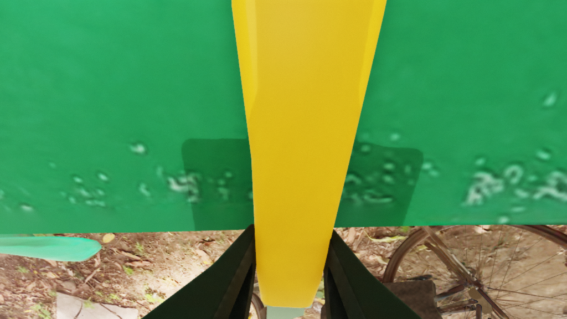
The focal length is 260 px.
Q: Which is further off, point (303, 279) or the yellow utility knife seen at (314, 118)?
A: Point (303, 279) sits farther back.
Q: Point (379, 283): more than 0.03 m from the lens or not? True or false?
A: true
